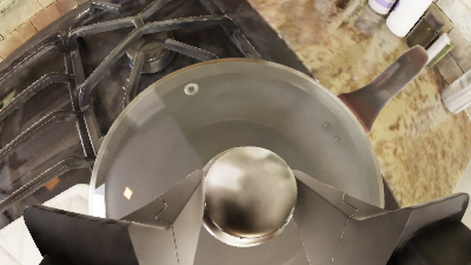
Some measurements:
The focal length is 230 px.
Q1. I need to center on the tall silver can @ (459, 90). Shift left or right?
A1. right

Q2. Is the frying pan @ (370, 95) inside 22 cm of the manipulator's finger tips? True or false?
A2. True

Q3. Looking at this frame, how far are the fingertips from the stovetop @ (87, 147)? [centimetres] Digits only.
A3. 19.2

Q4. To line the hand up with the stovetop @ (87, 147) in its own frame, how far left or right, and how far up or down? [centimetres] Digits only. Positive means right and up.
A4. [-15.6, -2.8]

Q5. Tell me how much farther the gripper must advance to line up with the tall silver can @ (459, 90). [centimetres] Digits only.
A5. 15.8

